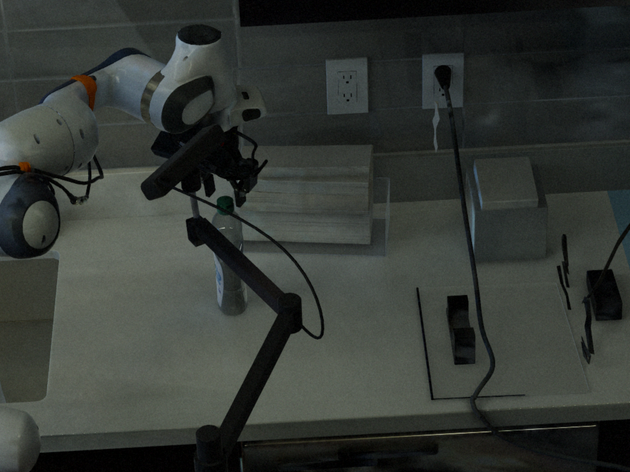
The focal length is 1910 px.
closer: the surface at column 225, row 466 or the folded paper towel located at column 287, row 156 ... the surface at column 225, row 466
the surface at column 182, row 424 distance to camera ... 10 feet
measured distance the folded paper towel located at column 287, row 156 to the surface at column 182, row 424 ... 2 feet
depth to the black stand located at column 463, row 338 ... 10 feet
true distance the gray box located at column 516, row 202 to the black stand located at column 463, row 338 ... 1 foot
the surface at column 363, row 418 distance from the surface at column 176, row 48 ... 2 feet
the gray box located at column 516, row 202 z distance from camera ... 11 feet
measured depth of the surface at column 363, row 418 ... 10 feet
